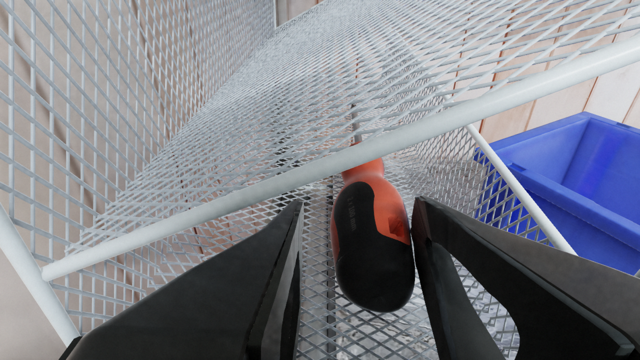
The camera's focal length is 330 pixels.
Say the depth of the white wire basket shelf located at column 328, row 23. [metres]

0.175 m

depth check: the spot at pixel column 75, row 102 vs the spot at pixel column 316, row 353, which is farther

The spot at pixel column 316, row 353

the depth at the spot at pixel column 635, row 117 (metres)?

0.475 m

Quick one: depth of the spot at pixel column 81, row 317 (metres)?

0.078 m

